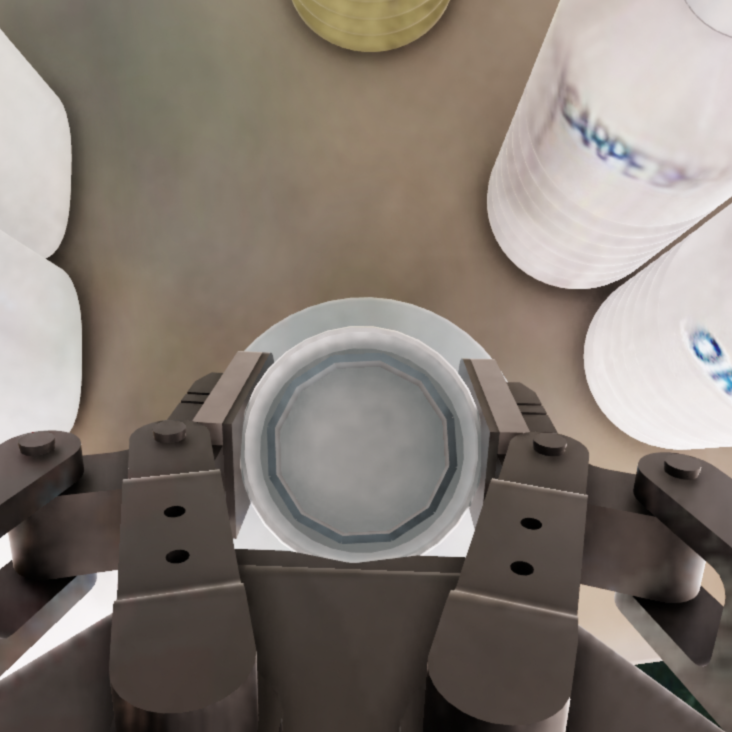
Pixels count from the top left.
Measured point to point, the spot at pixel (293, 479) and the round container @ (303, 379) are 1.9 cm apart.
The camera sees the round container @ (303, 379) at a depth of 13.8 cm.
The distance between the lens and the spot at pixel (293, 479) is 14.3 cm.
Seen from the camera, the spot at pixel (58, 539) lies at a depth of 11.4 cm.
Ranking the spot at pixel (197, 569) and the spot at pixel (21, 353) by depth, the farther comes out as the spot at pixel (21, 353).
